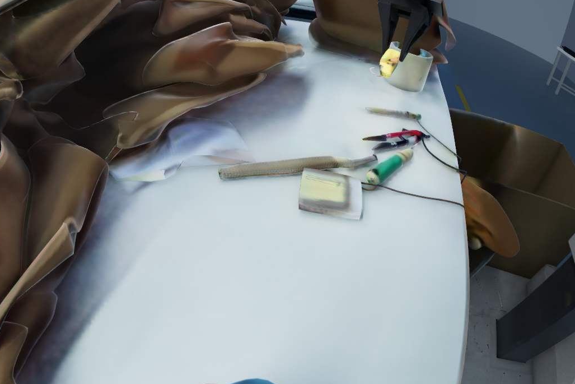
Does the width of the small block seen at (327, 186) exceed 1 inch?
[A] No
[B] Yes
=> [B]
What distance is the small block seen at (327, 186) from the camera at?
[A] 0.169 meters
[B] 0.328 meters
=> [B]
